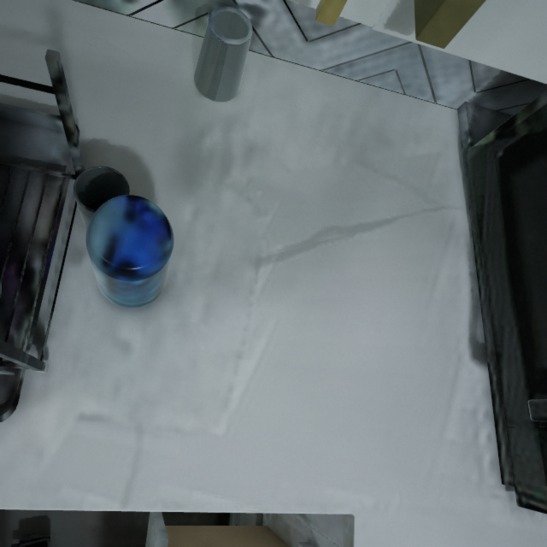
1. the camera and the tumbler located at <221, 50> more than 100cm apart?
no
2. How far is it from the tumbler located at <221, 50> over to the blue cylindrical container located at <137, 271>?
about 31.9cm
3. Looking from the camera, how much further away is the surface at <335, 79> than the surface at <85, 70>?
about 12.1cm
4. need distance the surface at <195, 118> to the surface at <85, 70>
about 15.5cm
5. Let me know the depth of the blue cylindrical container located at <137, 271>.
about 41.8cm
